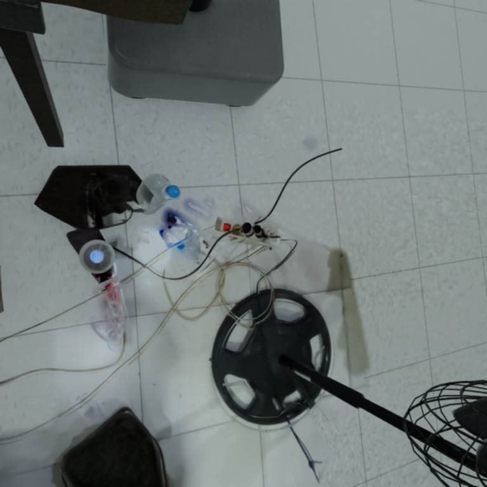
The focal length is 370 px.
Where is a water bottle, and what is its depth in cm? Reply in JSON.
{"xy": [147, 194], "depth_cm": 95.9}
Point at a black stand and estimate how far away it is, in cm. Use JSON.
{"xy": [280, 385], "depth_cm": 132.9}
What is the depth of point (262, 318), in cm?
132.5
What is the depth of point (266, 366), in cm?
130.4
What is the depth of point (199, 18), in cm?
103.5
